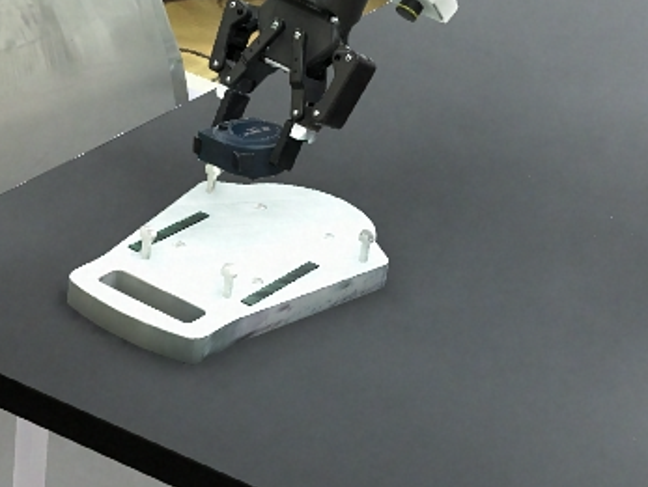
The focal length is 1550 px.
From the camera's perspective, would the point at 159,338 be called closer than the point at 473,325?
Yes

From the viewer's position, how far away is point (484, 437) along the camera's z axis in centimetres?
109.1

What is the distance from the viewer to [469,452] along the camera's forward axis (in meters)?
1.072

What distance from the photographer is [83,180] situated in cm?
136.0

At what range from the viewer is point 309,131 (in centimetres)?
117.6

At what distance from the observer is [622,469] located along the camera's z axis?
1.079 metres

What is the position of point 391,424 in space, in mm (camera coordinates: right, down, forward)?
(47, 128, 1090)

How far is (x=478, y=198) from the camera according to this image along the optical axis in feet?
4.725

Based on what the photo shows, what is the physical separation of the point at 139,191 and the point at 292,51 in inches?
9.66

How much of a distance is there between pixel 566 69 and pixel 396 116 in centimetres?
29.3

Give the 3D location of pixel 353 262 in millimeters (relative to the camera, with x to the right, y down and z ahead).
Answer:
(24, 15, 1248)

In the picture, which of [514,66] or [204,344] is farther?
[514,66]

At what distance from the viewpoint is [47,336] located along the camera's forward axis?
113.1 centimetres

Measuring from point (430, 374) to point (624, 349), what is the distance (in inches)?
6.95

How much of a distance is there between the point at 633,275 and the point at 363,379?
329 millimetres

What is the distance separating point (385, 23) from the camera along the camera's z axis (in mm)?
1833
